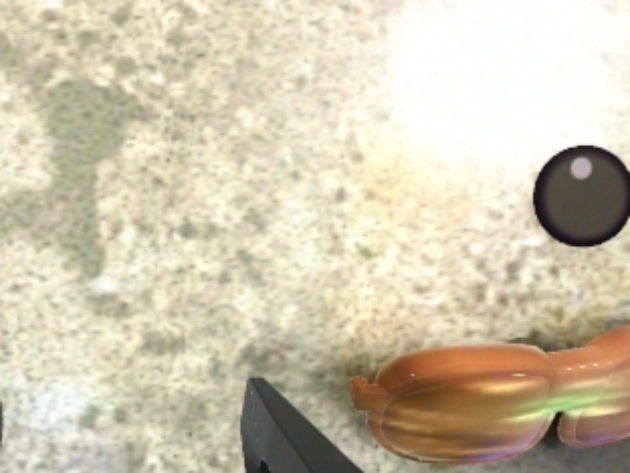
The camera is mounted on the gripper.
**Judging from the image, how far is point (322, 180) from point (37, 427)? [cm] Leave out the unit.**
12.4

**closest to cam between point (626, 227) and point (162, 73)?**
point (162, 73)

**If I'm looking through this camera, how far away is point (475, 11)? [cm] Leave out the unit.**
20.9

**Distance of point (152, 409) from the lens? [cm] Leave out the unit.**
17.8

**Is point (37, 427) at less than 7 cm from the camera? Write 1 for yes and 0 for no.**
0

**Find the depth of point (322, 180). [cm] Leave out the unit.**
19.4

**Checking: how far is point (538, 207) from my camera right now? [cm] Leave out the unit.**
21.7

